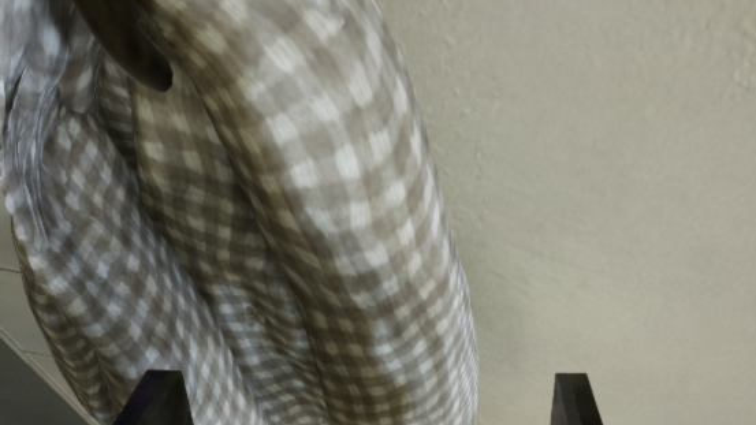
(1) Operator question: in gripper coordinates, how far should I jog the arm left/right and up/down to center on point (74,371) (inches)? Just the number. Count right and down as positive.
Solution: (-4.2, 1.4)
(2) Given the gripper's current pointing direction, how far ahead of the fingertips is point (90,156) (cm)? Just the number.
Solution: 2.9
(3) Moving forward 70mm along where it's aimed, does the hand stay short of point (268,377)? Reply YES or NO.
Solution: NO.
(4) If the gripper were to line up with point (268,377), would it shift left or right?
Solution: left
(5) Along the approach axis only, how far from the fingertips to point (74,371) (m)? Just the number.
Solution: 0.055
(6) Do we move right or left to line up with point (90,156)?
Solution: left
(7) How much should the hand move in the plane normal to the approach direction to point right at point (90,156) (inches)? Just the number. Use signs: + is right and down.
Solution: (-2.8, -1.8)
